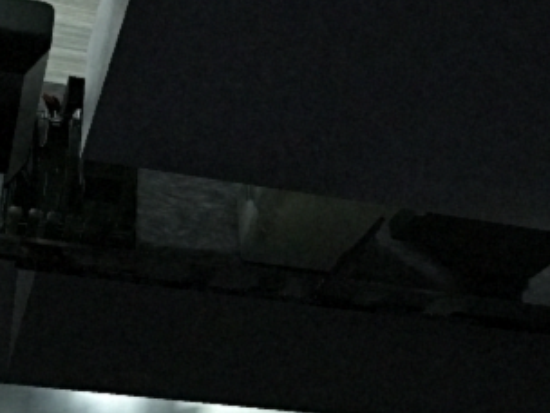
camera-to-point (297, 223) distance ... 2.01 meters
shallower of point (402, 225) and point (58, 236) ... Point (58, 236)
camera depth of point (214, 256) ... 2.14 meters
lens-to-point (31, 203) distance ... 2.00 meters
